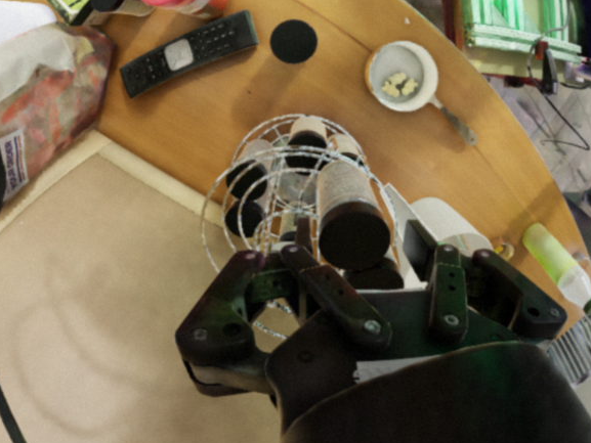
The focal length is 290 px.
Q1. Compared to the surface at 70,274, how much farther from the lens is the green bottle located at 560,259, in centimetres? Roughly is fine. Write numbers in words.
A1. Eleven centimetres.

Q2. Would you say the surface at 470,266 or the black remote control located at 204,41 is farther from the camera?
A2. The black remote control located at 204,41.

Q3. What's the distance to the surface at 548,119 from the camera position, in centimetres? Roughly is fine. Write numbers in words.
A3. One hundred five centimetres.

Q4. How far is the green bottle located at 560,259 to the black remote control located at 204,41, in centimetres? Roughly is fine. Write numbers in words.
A4. Sixty-two centimetres.

Q5. which one closer to camera, the surface at 116,226 or the surface at 407,113?
A5. The surface at 116,226.

Q6. At what distance from the camera does the round metal container located at 397,57 appear, in centimetres? Roughly is fine. Write numbers in words.
A6. Thirty centimetres.

Q7. Which is closer: the surface at 204,393, the surface at 448,14?
A7. The surface at 204,393.

